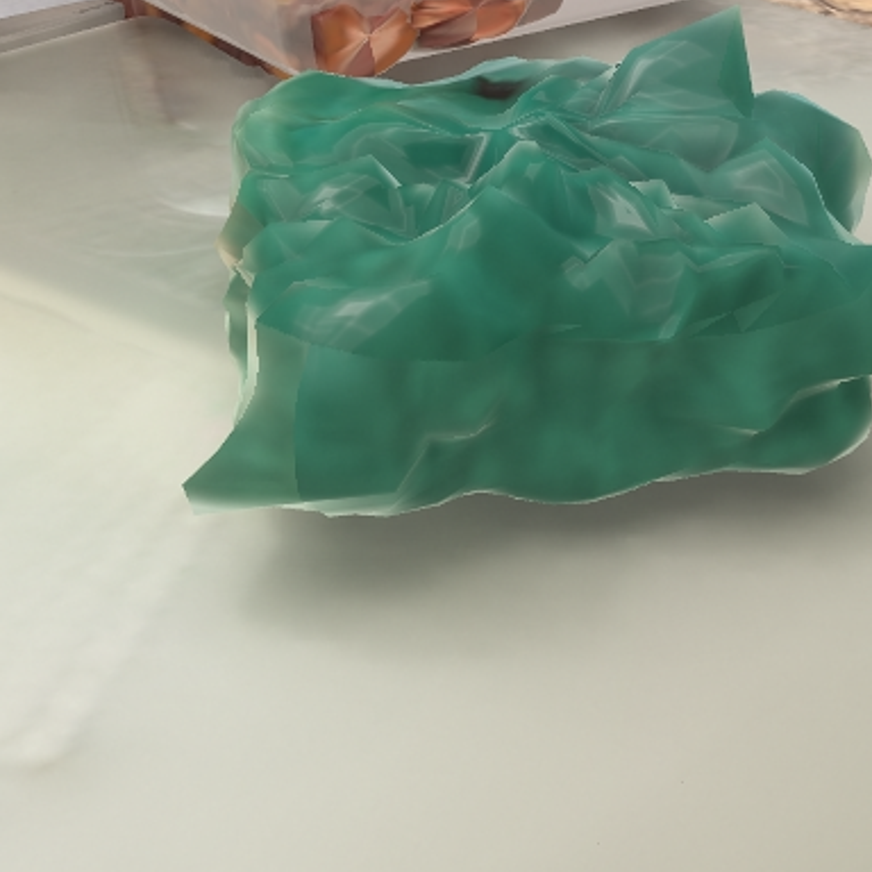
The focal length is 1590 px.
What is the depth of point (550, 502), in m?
0.43
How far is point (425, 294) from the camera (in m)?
0.39
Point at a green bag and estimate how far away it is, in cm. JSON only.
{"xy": [607, 362], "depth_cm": 42.0}
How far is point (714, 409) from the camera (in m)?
0.42
